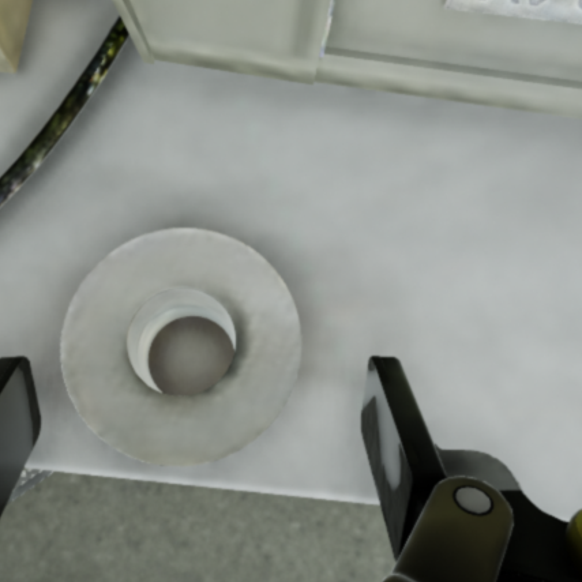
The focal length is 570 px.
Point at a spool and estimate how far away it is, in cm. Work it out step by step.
Location: (94, 344)
Edge pixels: (60, 346), (300, 346)
Apparent size = 300 - 60 = 240 px
Actual size: about 5.1 cm
Depth = focal length * actual size / apparent size = 570 * 5.1 / 240 = 12.1 cm
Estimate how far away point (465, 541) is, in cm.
7.9
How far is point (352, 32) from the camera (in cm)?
12.1
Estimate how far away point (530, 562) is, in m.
0.08
